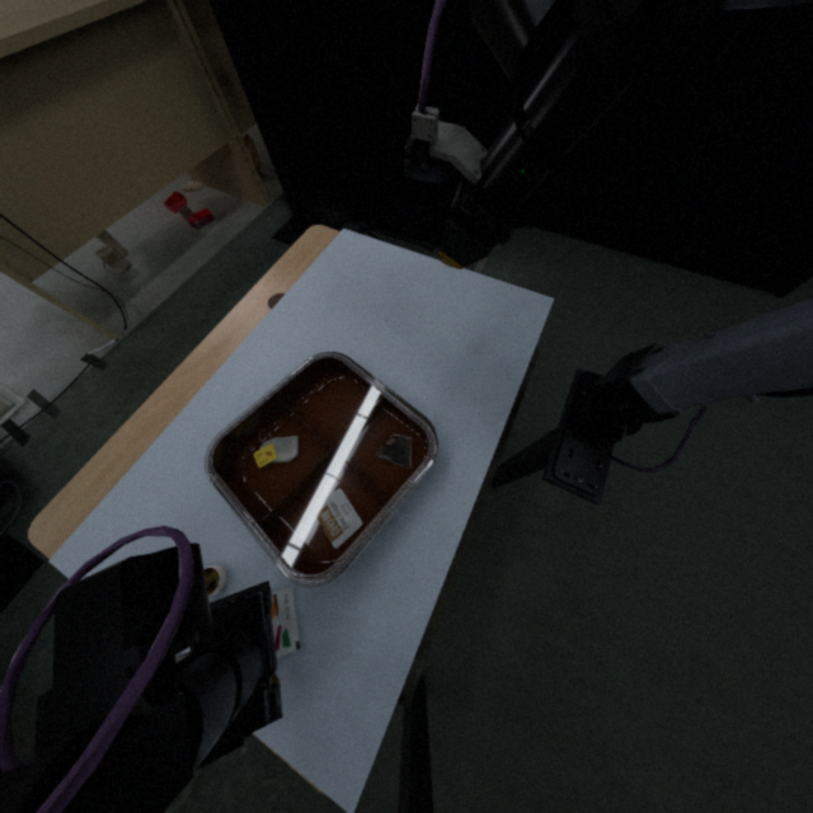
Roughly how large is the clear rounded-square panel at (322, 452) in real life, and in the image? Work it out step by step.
Physical size ≈ 25.3 cm
Endpoints: (252, 535), (382, 383)
Apparent size = √((382 - 252)² + (535 - 383)²) = 200 px
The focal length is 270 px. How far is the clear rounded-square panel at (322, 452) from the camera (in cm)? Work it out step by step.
Depth = focal length × physical size / apparent size = 270 × 25.3 / 200 = 34.2 cm
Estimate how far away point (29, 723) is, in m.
0.758
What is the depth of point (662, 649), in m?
0.782
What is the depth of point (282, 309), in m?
0.559
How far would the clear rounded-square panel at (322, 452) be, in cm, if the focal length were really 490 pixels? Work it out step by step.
Depth = focal length × physical size / apparent size = 490 × 25.3 / 200 = 62.0 cm
